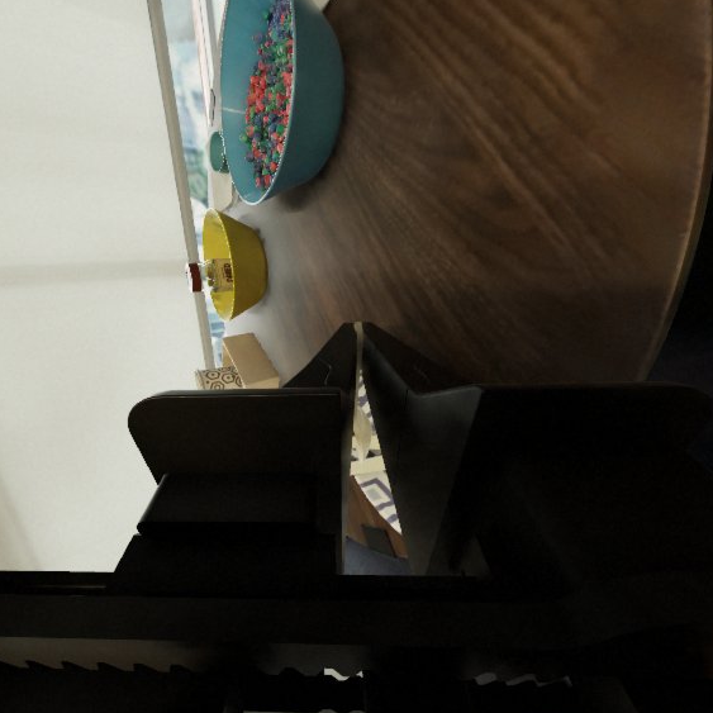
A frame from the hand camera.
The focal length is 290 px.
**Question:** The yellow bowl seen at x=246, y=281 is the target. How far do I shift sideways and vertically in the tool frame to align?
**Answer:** Left by 126 mm, down by 79 mm

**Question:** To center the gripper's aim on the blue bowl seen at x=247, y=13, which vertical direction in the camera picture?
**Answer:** Up

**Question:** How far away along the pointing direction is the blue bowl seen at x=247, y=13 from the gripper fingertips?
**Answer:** Approximately 273 mm

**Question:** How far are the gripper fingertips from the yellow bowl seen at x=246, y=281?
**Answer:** Approximately 332 mm

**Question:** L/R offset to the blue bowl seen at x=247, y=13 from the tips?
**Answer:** Left by 86 mm

